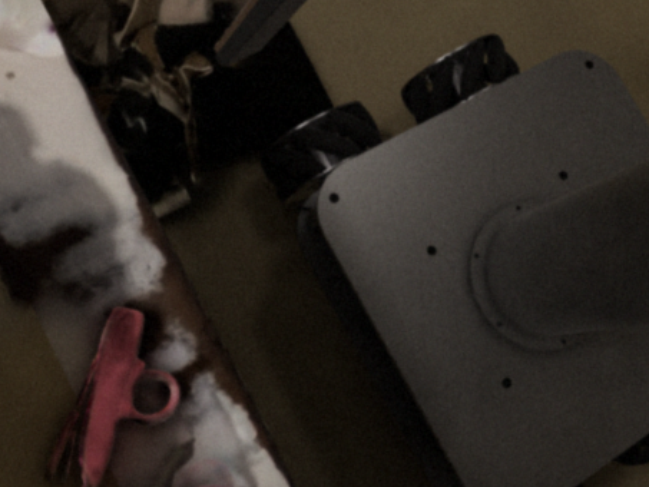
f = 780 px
the pink thread snips @ <121, 324> distance to camera: 434 millimeters.
distance from camera to pixel <596, 324>: 827 millimeters.
point-to-point distance the pink thread snips @ <121, 324>–pixel <378, 381>: 685 millimeters.
pixel <145, 109> distance to camera: 1161 millimeters.
